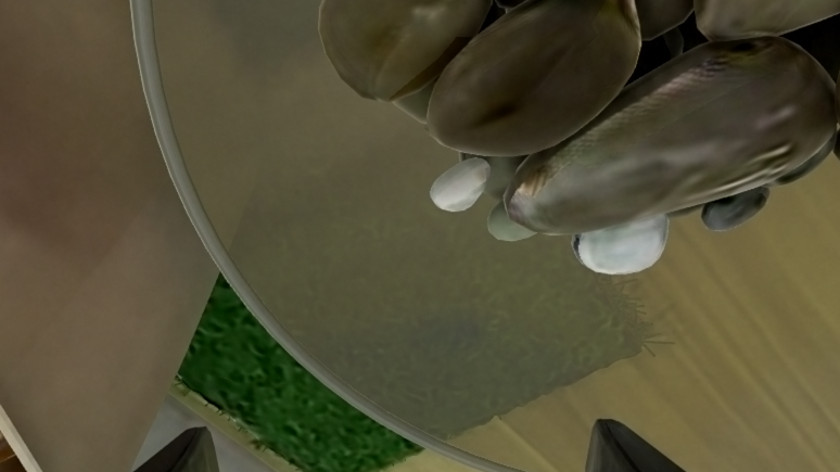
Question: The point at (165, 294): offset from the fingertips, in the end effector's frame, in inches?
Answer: 2.4 inches to the left; 0.6 inches down; 2.9 inches forward.

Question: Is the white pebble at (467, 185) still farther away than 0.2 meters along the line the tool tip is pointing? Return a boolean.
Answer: False

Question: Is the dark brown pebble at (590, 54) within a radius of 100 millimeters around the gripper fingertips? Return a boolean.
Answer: True

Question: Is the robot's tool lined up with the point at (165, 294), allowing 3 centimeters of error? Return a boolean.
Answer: False

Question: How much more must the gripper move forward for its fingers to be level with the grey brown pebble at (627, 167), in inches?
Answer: 2.6 inches.

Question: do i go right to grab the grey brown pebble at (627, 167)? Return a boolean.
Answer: True

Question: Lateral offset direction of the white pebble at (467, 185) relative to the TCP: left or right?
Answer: Right.

